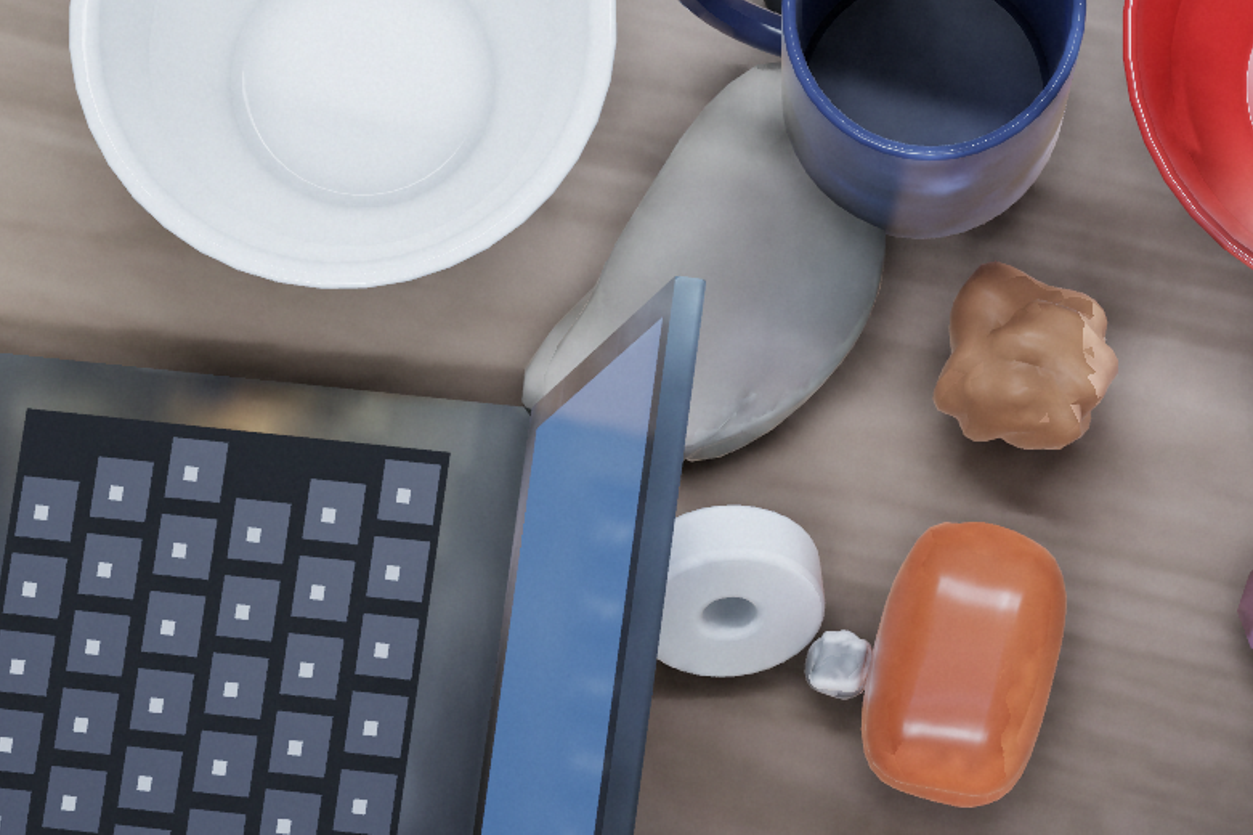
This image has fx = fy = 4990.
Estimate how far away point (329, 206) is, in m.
1.36
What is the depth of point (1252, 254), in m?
1.30
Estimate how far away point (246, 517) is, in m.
1.34
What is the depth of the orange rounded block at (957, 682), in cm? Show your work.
Physical size ~ 7.5 cm
Edges: (929, 799), (997, 525)
Size in pixels = sqrt((997 - 929)**2 + (799 - 525)**2) = 282 px
Depth = focal length * physical size / size in pixels = 4990 * 7.5 / 282 = 132.7 cm
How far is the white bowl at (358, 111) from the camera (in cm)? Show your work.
Physical size ~ 14.4 cm
Edges: (69, 48), (615, 48)
Size in pixels = 615 - 69 = 546 px
Depth = focal length * physical size / size in pixels = 4990 * 14.4 / 546 = 131.6 cm
